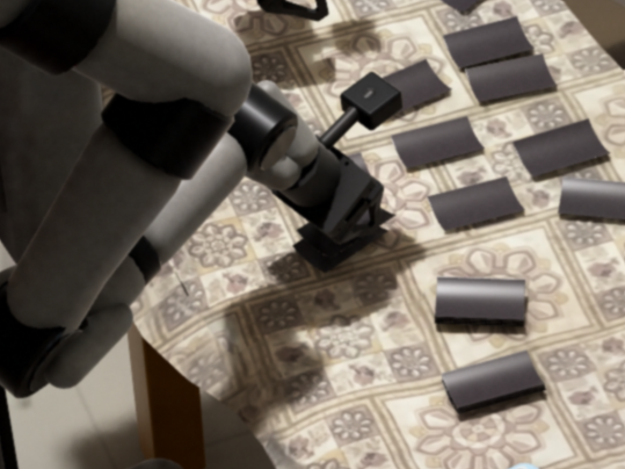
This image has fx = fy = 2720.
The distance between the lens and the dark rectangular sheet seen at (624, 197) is 2.60 meters.
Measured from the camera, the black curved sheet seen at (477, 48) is 2.74 meters away.
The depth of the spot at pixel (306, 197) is 2.43 meters.
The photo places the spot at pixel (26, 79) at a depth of 2.17 meters.
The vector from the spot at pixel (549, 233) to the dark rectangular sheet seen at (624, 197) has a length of 0.09 meters.
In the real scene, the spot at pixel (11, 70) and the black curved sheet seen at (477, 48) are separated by 0.72 meters, point to point.
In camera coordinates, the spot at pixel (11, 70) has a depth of 2.15 meters.
